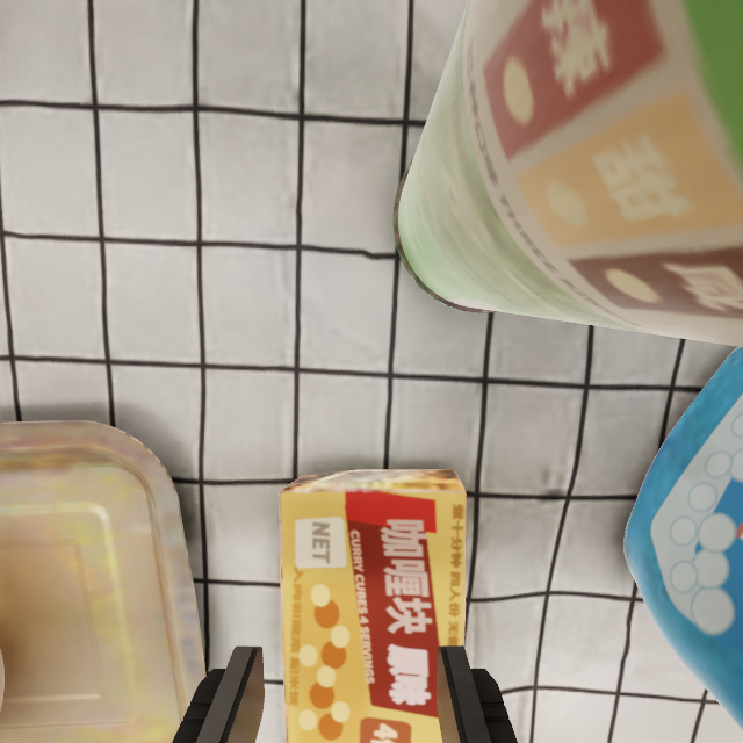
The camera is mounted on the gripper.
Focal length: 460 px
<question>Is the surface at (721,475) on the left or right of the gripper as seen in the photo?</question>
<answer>Right</answer>
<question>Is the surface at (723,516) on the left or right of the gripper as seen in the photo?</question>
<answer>Right</answer>
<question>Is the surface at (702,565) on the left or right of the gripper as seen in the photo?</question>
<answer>Right</answer>
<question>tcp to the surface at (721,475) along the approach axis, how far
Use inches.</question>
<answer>Approx. 1.4 inches</answer>
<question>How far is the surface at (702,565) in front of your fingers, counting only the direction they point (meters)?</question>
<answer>Approx. 0.022 meters</answer>
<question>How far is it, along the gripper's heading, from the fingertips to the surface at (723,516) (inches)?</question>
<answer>Approx. 1.0 inches</answer>
